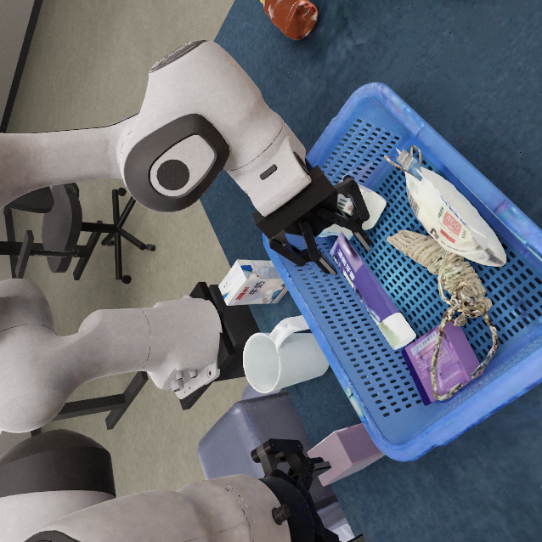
Question: Pick the nearer of the purple toothpaste tube seen at <378, 302> and the spot at <53, 492>. Format: JSON
Answer: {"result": "spot at <53, 492>"}

Question: What's the range from the camera to the purple package seen at <460, 354> (centimetres)? A rough figure will do. Format: JSON
Answer: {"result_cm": 51}

Question: Tell me the distance from the camera to the blue basket seen at <539, 363>. Answer in centimetres. A rough figure will do. Format: JSON
Answer: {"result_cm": 40}

Question: Report the depth value at the spot at <404, 31>. Answer in centimetres. A rough figure will do. Format: JSON
Answer: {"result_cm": 60}

